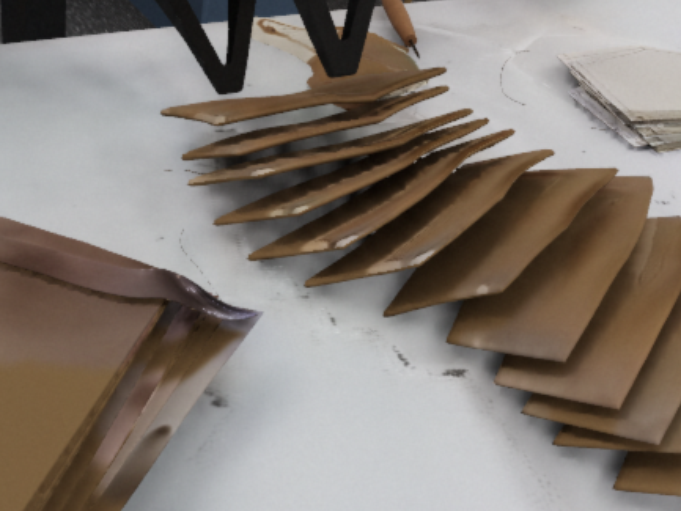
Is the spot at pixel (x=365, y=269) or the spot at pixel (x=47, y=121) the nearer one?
The spot at pixel (x=365, y=269).
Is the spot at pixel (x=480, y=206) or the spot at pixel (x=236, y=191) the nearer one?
The spot at pixel (x=480, y=206).
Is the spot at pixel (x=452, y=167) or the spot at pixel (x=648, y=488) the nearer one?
The spot at pixel (x=648, y=488).
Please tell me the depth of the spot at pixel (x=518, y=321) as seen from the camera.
367 mm.
